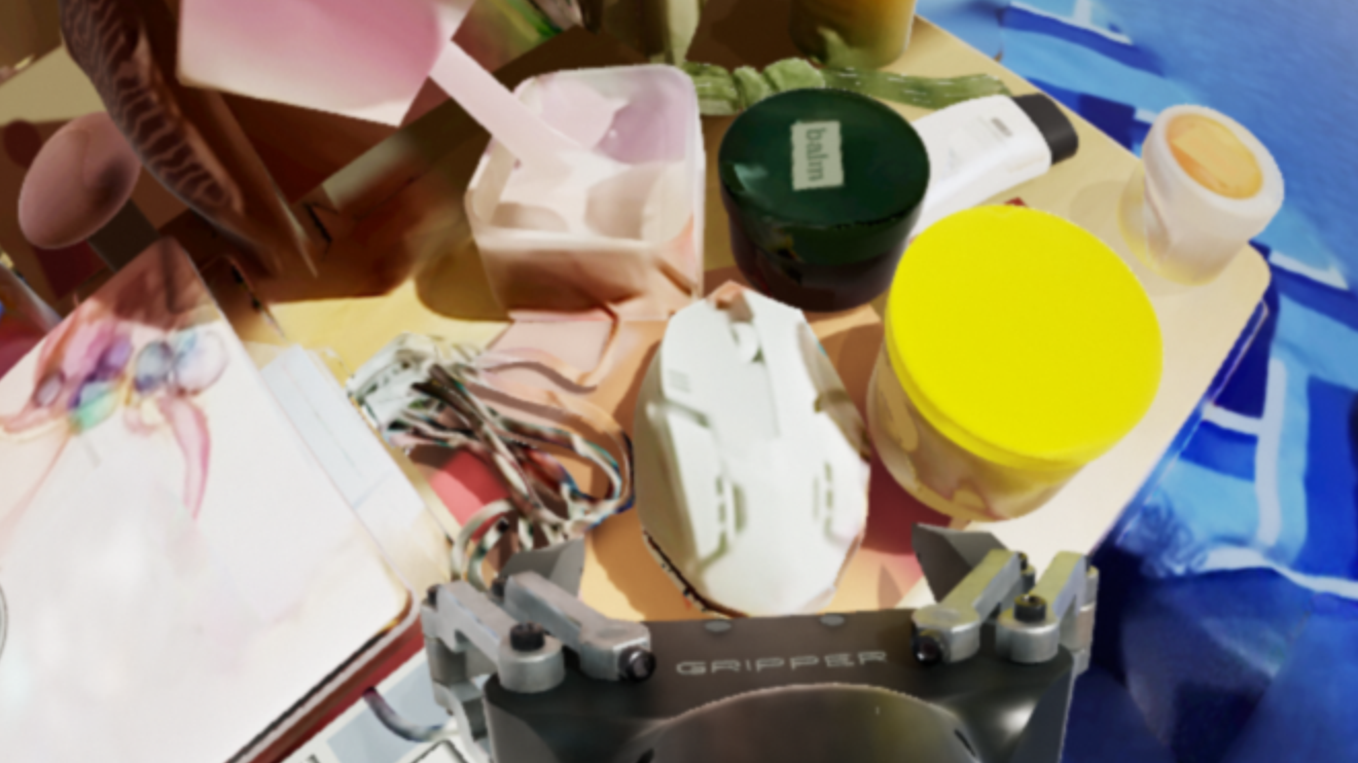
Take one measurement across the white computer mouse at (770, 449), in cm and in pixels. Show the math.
Physical span ≈ 8.0 cm
Edges: (634, 449), (869, 449)
Span in pixels = 869 − 634 = 235 px
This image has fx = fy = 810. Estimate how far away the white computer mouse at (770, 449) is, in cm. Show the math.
Depth = focal length × physical span / span in pixels = 810 × 8.0 / 235 = 27.6 cm
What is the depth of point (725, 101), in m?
0.376
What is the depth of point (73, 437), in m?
0.264
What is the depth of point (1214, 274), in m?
0.325
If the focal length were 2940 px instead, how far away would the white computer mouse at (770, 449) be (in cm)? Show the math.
Depth = focal length × physical span / span in pixels = 2940 × 8.0 / 235 = 100.1 cm
